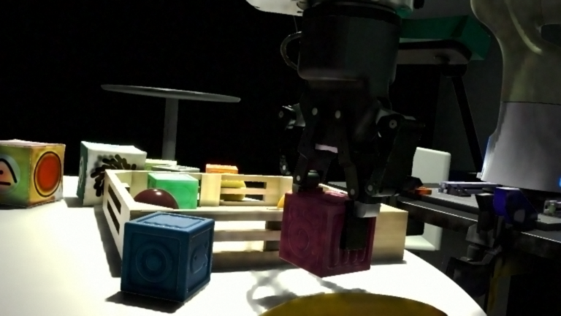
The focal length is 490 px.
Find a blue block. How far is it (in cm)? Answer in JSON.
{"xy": [175, 257], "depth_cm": 36.5}
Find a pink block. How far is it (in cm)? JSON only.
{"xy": [302, 236], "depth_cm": 36.9}
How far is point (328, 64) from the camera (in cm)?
34.4
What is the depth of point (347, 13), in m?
0.337
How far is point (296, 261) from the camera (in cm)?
37.5
